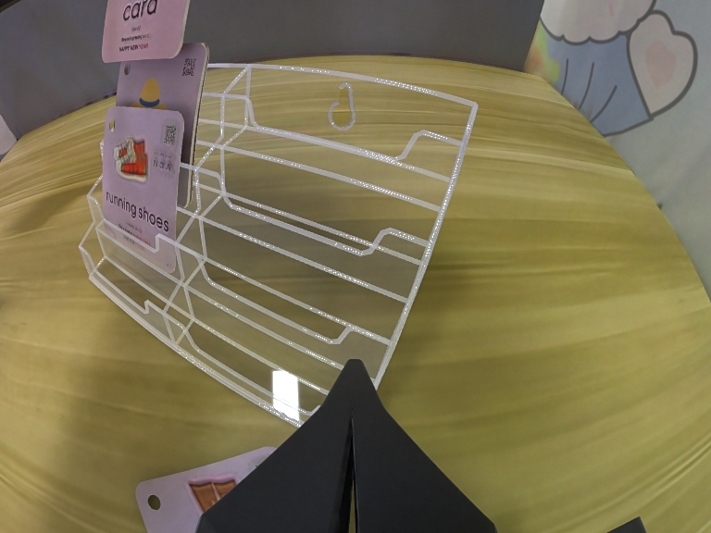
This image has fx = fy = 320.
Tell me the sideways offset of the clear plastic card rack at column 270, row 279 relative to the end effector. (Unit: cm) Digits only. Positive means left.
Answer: +3.6
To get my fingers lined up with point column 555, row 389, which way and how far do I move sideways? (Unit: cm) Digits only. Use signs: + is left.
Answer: -9.9
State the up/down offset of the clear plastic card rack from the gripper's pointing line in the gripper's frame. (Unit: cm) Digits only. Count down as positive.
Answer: -1.7
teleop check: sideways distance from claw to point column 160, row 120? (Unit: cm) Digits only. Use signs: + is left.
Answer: +8.9
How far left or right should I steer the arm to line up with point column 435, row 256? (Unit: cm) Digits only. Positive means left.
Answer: -4.3
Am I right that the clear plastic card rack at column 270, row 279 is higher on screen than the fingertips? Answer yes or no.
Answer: yes
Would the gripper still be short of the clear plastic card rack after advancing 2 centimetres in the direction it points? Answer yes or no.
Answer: yes
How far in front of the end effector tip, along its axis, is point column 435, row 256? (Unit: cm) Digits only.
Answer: 7.9
